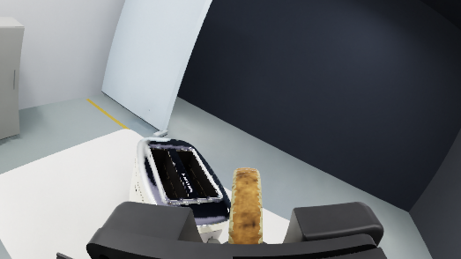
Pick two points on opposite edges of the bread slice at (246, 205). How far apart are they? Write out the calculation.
Actual size ≈ 1.9 cm
Endpoints: (230, 205), (261, 205)
Size in the image = 261 - 230 = 31 px
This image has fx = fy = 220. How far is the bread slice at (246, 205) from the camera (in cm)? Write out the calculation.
Depth = focal length · actual size / size in the image = 220 · 1.9 / 31 = 13.5 cm
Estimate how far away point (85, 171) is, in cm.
48.7
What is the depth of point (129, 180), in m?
0.547
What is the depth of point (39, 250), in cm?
23.8
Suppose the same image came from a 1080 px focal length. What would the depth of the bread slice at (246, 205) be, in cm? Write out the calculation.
Depth = focal length · actual size / size in the image = 1080 · 1.9 / 31 = 66.2 cm
